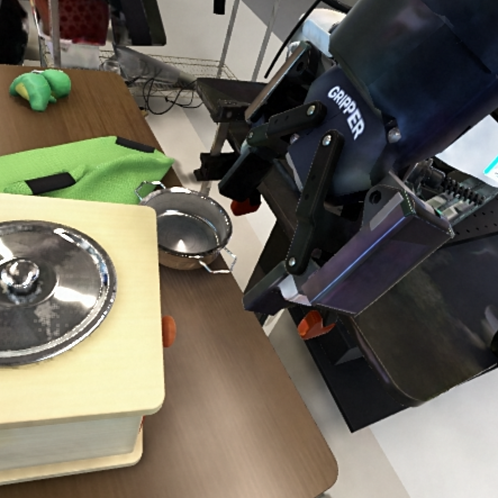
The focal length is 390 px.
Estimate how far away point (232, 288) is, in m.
0.398
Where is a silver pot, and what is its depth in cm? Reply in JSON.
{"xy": [199, 234], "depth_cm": 43.2}
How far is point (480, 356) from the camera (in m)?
0.428
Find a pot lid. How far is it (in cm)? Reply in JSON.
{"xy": [20, 295], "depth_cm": 20.5}
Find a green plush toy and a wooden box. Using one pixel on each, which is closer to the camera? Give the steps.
Green plush toy: pixel (32, 85), depth ≈ 47.5 cm
Wooden box: pixel (93, 389), depth ≈ 19.0 cm
Compare the depths: 19.0 < 47.5
Closer to the camera: wooden box
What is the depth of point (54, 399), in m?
0.182
